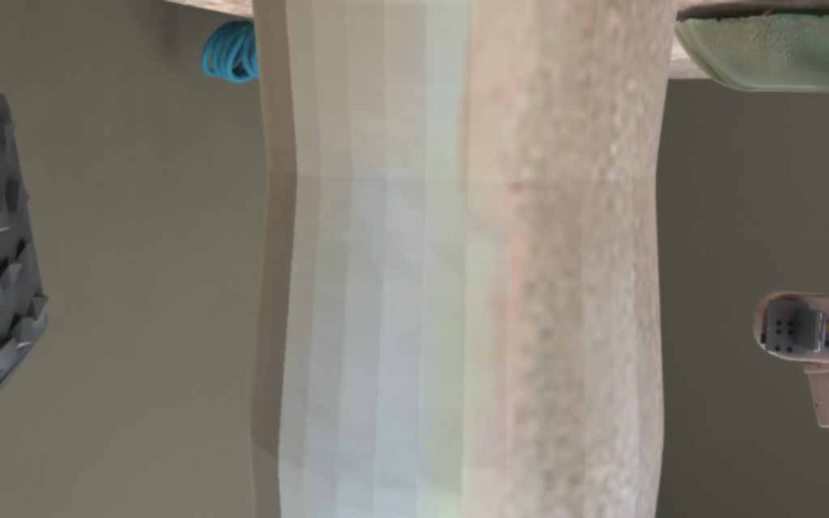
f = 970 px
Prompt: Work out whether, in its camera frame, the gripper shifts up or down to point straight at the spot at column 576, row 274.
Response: down

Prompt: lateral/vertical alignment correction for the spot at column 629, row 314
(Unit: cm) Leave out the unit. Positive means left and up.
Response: -2.1, -2.0

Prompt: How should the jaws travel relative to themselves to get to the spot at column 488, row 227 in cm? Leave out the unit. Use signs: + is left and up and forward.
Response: -0.3, -0.6, 1.4

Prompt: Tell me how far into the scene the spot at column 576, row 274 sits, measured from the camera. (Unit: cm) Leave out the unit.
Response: 11.0

